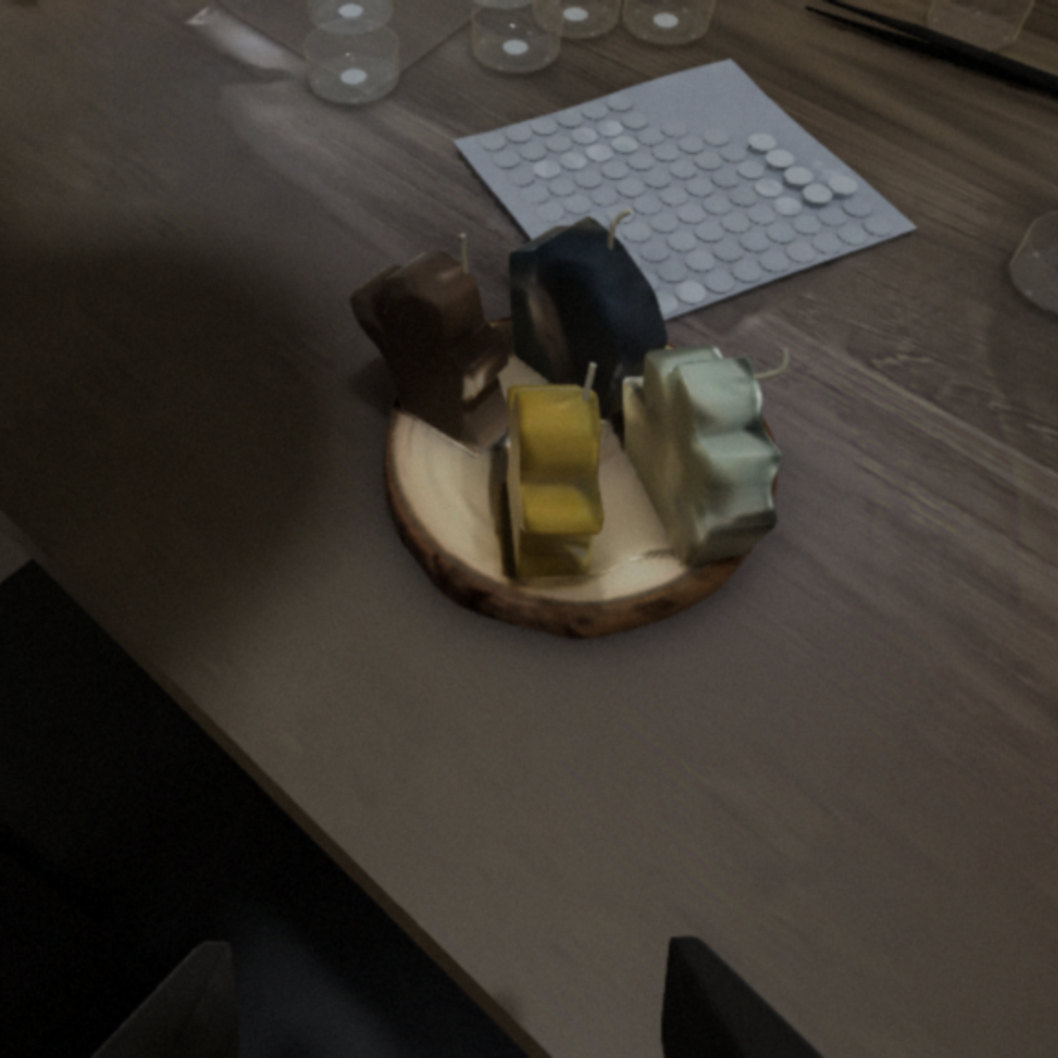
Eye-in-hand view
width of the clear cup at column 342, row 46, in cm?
Around 3.6cm, I'd say.

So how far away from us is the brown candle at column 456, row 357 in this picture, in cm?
I'd say 25.1cm.

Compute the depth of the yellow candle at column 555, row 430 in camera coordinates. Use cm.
Roughly 22.0cm from the viewpoint.

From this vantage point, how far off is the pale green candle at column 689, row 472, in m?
The pale green candle at column 689, row 472 sits about 0.238m away.

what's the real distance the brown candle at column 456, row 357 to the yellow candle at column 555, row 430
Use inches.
Somewhere around 1.7in.

